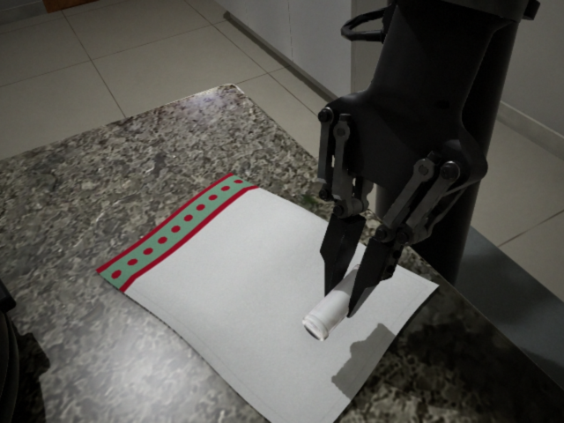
Input: Distance of pixel (507, 56) from the lens?
A) 49 cm B) 27 cm C) 89 cm
Output: A
Input: Pixel (224, 227) — depth?
A) 88 cm B) 42 cm
Output: B
Input: How far is pixel (515, 67) from where the picture was taken?
A) 160 cm B) 308 cm
Output: A
Input: closer one? pixel (398, 117) / pixel (471, 207)
A) pixel (398, 117) B) pixel (471, 207)
Output: A
